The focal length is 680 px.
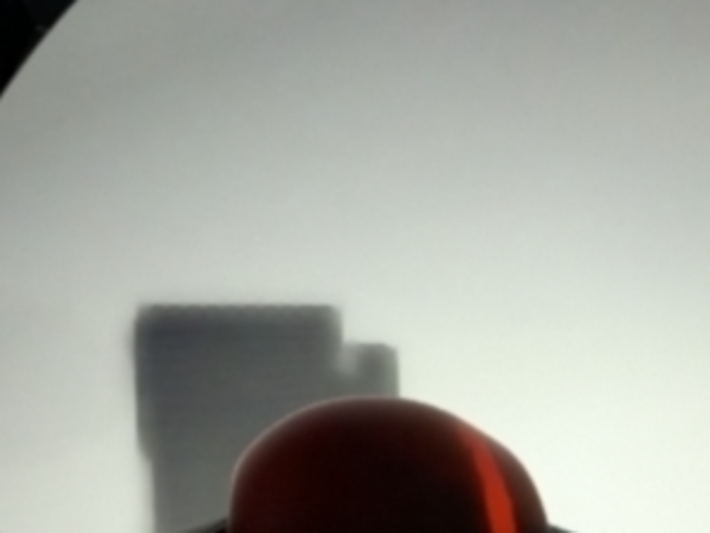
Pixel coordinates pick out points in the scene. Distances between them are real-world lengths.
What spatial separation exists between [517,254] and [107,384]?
244 millimetres

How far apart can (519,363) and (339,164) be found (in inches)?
6.41

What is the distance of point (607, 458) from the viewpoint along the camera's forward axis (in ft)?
1.16

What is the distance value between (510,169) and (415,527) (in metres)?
0.33

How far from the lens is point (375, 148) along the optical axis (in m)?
0.43

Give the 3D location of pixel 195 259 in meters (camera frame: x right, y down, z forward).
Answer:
(-0.094, -0.003, 0.398)

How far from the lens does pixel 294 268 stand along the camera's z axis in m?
0.40

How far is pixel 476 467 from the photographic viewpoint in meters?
0.14

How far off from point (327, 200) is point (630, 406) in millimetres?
209

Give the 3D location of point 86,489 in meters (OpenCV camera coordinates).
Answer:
(-0.140, 0.116, 0.344)

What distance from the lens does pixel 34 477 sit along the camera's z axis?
34.6cm

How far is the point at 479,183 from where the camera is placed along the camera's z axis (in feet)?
1.38

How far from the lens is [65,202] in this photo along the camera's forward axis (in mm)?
413

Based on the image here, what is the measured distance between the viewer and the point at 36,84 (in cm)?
44.9

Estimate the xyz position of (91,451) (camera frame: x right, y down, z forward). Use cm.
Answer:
(-14.0, 9.8, 35.2)

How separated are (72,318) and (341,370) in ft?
0.51

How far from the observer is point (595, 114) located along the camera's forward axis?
44.2 cm
